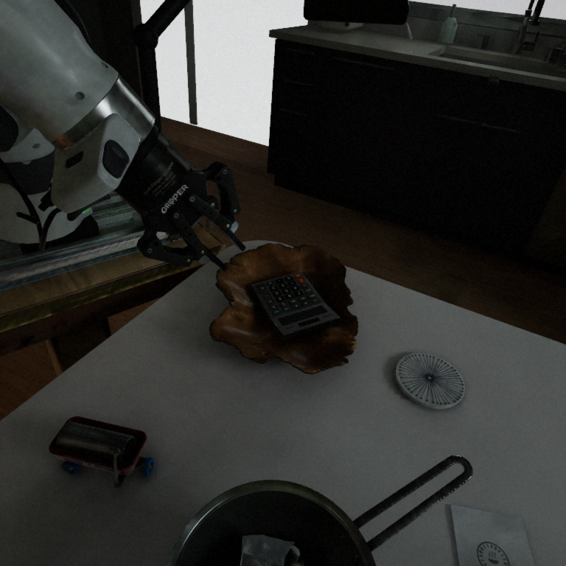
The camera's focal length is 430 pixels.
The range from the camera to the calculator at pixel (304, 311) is 71.0 centimeters.
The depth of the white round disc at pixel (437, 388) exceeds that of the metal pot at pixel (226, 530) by 21.3 centimeters.
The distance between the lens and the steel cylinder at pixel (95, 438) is 48.2 centimeters.
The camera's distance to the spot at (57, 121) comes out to 35.3 centimeters.
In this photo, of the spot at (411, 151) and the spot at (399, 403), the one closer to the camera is the spot at (399, 403).
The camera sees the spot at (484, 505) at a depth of 50.8 centimeters.
